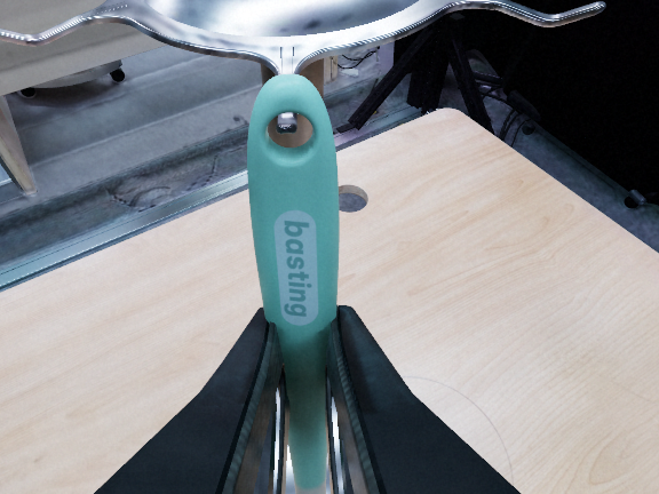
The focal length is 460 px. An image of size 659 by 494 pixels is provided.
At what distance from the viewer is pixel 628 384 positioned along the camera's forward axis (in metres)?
0.46

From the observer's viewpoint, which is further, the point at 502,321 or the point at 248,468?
the point at 502,321

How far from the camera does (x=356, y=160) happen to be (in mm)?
647

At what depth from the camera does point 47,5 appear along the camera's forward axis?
110.0 centimetres

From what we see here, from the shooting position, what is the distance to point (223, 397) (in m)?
0.06

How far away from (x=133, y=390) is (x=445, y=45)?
142.1 cm

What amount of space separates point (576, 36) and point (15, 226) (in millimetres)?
1773

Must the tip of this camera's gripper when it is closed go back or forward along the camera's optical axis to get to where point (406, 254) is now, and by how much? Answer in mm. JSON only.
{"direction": "forward", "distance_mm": 448}

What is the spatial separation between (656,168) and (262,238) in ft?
5.11

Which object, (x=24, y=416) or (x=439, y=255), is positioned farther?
(x=439, y=255)

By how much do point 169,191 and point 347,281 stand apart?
3.530 ft

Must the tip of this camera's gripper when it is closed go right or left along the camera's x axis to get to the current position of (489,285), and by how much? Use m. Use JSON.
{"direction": "right", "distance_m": 0.180}

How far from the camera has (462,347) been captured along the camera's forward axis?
18.73 inches

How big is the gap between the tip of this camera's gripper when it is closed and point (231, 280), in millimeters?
430

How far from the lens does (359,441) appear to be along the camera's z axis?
0.177 ft

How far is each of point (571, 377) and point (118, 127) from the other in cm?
163.9

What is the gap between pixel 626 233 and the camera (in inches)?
22.71

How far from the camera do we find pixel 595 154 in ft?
4.79

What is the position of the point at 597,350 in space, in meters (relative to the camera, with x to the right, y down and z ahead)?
(0.262, 0.102, 0.480)

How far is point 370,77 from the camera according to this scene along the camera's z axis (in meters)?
1.86

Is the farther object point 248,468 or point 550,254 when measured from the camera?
point 550,254

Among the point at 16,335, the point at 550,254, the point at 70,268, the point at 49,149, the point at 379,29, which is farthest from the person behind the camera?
the point at 49,149

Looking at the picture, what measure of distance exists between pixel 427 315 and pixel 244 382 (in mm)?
449

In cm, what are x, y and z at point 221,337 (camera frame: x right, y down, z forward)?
(-11.3, 9.4, 47.0)

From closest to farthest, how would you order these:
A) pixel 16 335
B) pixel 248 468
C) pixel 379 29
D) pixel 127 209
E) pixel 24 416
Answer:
pixel 248 468
pixel 379 29
pixel 24 416
pixel 16 335
pixel 127 209

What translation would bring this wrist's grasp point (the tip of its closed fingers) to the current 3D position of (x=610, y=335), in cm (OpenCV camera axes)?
(28.6, 7.1, 39.2)

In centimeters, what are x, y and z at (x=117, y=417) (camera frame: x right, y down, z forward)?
(-19.8, 16.0, 41.4)
